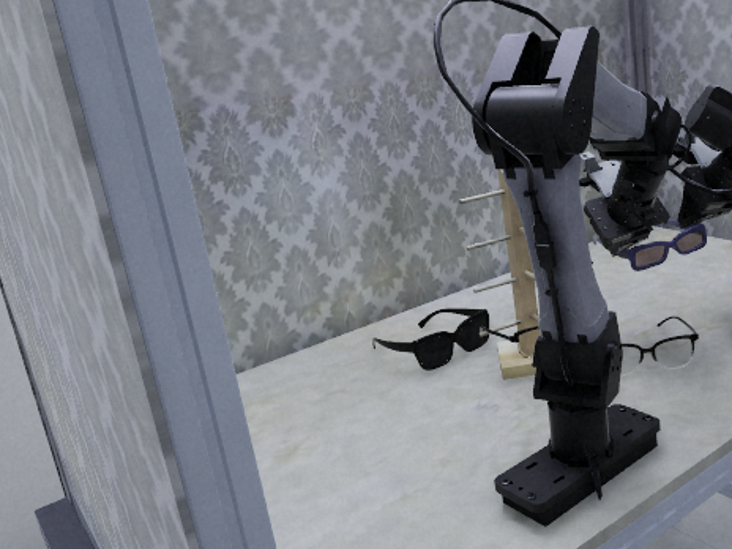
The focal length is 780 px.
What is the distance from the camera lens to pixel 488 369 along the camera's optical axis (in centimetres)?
111.2

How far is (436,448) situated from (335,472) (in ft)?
0.387

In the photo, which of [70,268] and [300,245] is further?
[300,245]

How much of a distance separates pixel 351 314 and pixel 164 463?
93.2 cm

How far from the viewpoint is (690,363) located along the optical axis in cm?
100.8

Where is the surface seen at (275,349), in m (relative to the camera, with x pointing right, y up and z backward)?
(-0.134, -0.117, -1.317)

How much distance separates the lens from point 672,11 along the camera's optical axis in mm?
1492

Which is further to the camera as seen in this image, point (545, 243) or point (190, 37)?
point (190, 37)

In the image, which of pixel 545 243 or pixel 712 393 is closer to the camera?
pixel 545 243

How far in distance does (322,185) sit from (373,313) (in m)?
0.245

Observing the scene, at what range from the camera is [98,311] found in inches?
19.21

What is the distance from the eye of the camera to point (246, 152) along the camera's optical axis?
4.036 feet

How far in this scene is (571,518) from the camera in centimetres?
76.4

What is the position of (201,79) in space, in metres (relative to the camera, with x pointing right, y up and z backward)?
(-0.225, 0.281, -1.178)

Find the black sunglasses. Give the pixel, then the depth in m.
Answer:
[429,349], 1.137 m

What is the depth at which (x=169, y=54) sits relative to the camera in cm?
115.1

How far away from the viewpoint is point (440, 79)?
53.83 inches

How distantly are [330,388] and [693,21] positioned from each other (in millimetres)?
1014
